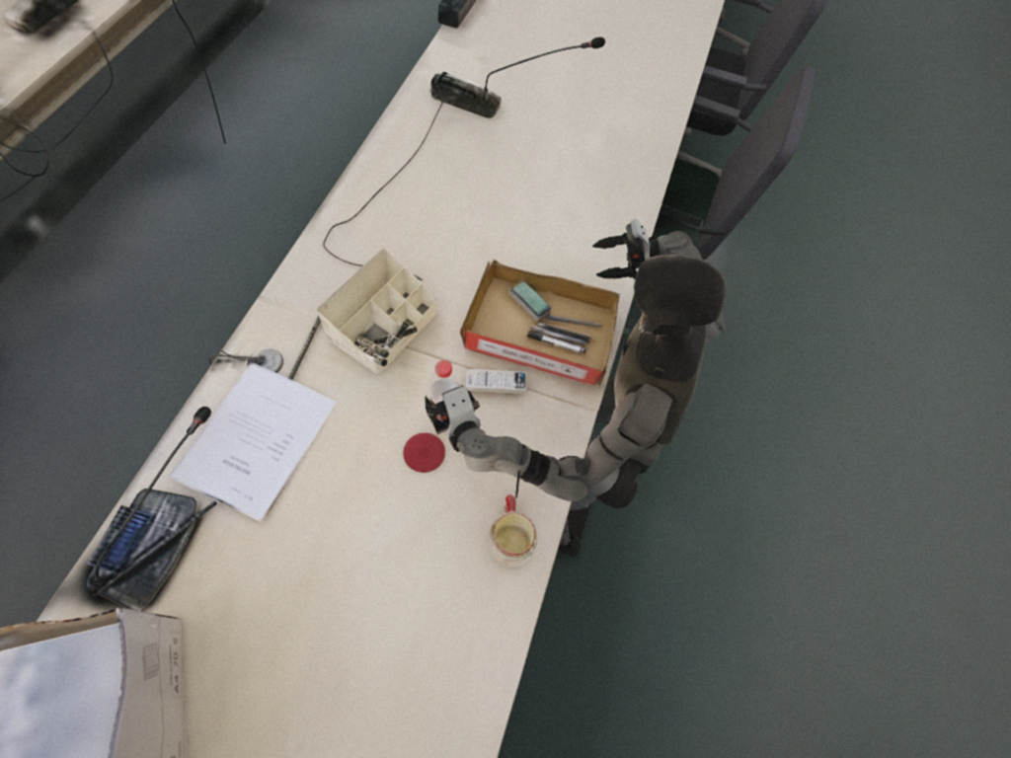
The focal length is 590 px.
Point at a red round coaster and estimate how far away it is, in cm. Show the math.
Pixel: (419, 446)
Endpoints: (402, 452), (445, 452)
Size in pixels = 445 - 402 = 43 px
Actual size: about 9.0 cm
Depth = focal length * actual size / size in pixels = 590 * 9.0 / 43 = 123.5 cm
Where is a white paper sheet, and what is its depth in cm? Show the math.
Pixel: (253, 424)
Endpoints: (215, 500), (289, 379)
Size in pixels = sqrt((289 - 215)^2 + (500 - 379)^2) = 142 px
Actual size: about 29.0 cm
Depth = focal length * actual size / size in pixels = 590 * 29.0 / 142 = 120.5 cm
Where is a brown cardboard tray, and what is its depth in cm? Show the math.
Pixel: (570, 298)
Endpoints: (471, 302), (613, 341)
Size in pixels = sqrt((613 - 471)^2 + (341 - 302)^2) = 147 px
Actual size: about 35.0 cm
Depth = focal length * actual size / size in pixels = 590 * 35.0 / 147 = 140.5 cm
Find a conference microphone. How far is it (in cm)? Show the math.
Pixel: (116, 553)
Endpoints: (140, 491), (182, 524)
Size in pixels = sqrt((182 - 140)^2 + (524 - 491)^2) = 53 px
Actual size: about 10.0 cm
Depth = focal length * actual size / size in pixels = 590 * 10.0 / 53 = 111.3 cm
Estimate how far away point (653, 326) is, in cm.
94.3
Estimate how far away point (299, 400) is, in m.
1.283
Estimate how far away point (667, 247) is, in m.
1.296
